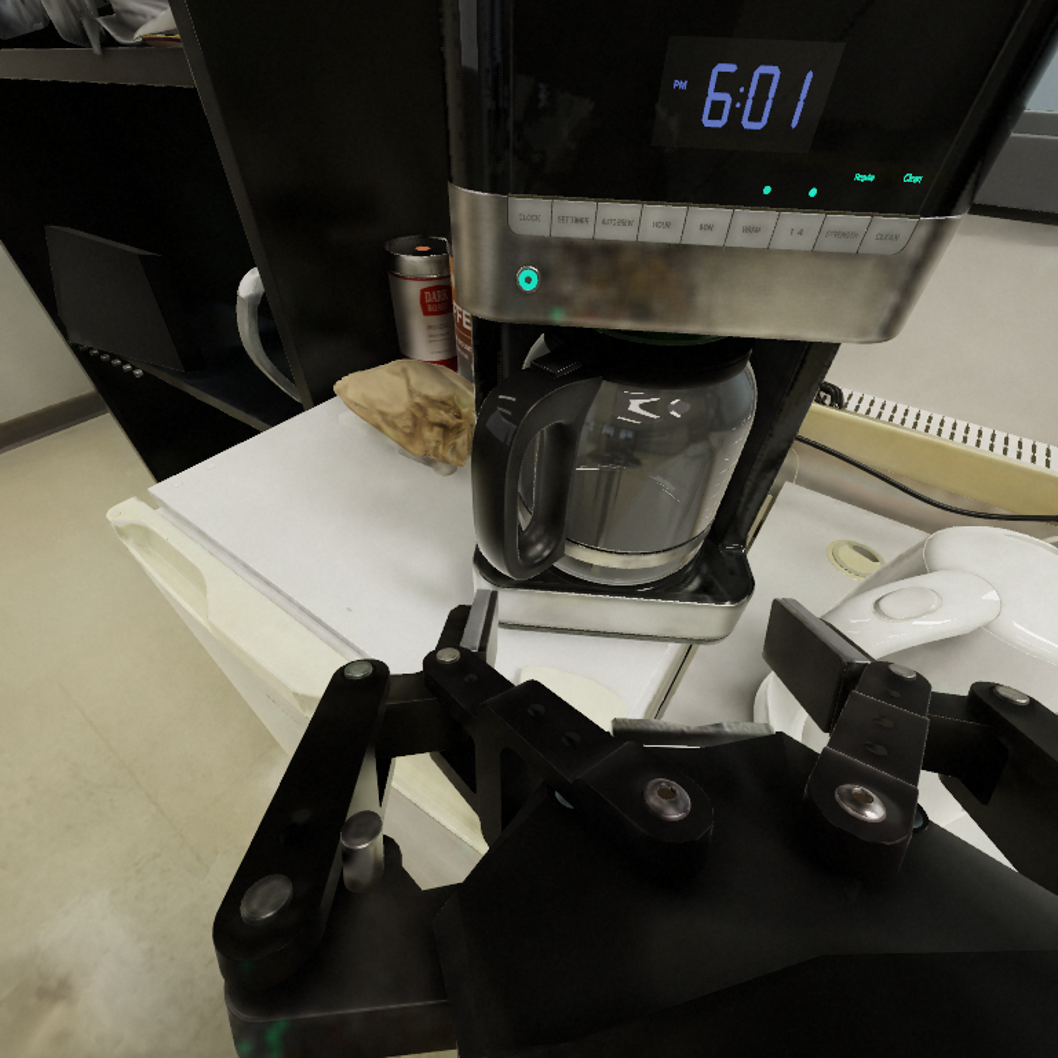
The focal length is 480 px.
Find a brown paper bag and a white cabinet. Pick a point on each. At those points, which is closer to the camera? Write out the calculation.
Brown paper bag: at (437, 422), depth ≈ 47.8 cm
White cabinet: at (232, 599), depth ≈ 37.8 cm
Depths: 37.8 < 47.8
Answer: white cabinet
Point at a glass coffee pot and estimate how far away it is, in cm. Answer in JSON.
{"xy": [624, 462], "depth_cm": 25.7}
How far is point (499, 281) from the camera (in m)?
0.196
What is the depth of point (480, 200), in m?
0.179
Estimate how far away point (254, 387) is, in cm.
86.1
